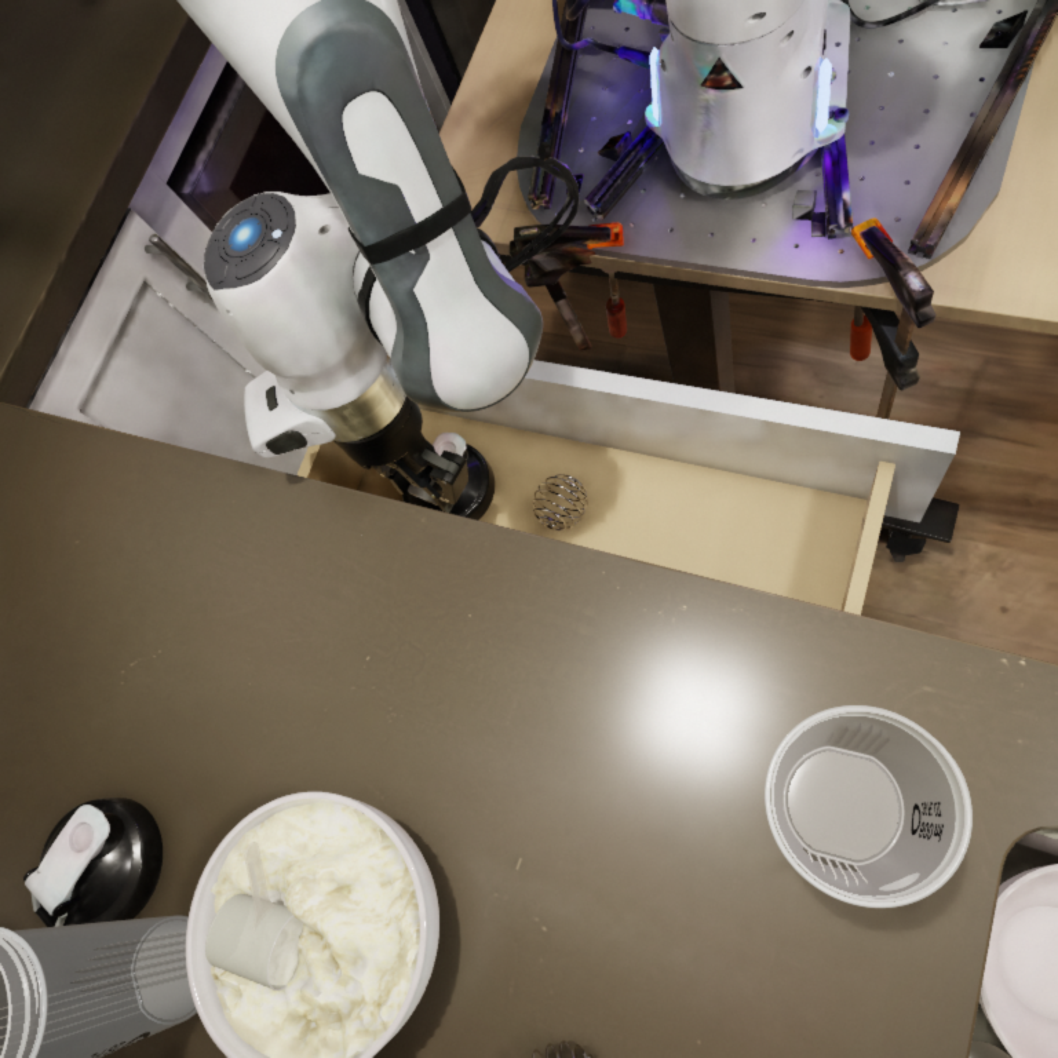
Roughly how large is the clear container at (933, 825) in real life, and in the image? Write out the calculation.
Real size ≈ 9.5 cm
Edges: (800, 874), (935, 739)
Size in pixels = √((935 - 800)² + (874 - 739)²) = 191 px
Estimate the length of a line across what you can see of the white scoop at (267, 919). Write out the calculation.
Real size ≈ 5.2 cm
Edges: (227, 900), (300, 935)
Size in pixels = √((300 - 227)² + (935 - 900)²) = 81 px
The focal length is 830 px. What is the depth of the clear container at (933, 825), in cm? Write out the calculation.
Distance = focal length × real size / size in pixels = 830 × 9.5 / 191 = 41.3 cm
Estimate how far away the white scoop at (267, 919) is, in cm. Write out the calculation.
Distance = focal length × real size / size in pixels = 830 × 5.2 / 81 = 53.3 cm
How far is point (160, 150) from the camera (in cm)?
98.7
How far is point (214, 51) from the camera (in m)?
1.026
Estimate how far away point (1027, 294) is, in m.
0.709
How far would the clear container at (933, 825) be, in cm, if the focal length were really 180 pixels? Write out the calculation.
Distance = focal length × real size / size in pixels = 180 × 9.5 / 191 = 9.0 cm
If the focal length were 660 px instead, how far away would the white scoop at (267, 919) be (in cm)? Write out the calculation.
Distance = focal length × real size / size in pixels = 660 × 5.2 / 81 = 42.4 cm
